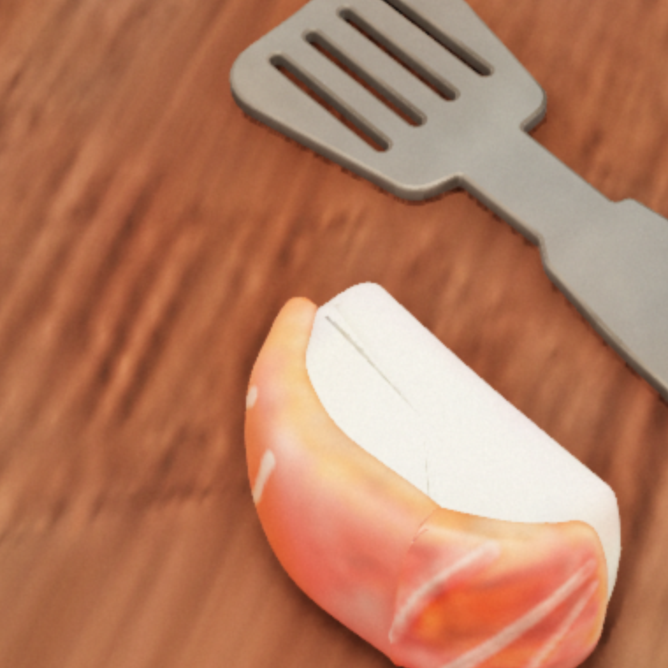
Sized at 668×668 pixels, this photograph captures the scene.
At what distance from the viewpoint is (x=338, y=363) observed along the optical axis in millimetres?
389

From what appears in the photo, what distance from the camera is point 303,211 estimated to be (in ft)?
1.444

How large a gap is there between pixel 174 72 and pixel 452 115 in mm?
43

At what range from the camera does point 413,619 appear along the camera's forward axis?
1.239 feet

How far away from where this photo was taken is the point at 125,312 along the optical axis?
16.92 inches

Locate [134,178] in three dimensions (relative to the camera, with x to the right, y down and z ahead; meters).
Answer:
(-0.029, -0.023, 0.444)

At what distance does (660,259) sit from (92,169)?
8.3cm

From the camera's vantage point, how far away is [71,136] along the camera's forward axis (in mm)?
450

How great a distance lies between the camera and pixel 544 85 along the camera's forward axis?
454 mm

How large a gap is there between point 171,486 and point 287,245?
0.144 feet

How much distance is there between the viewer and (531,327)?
1.400 ft

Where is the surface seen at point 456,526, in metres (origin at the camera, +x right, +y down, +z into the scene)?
(0.015, 0.023, 0.370)

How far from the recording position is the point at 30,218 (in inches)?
17.33
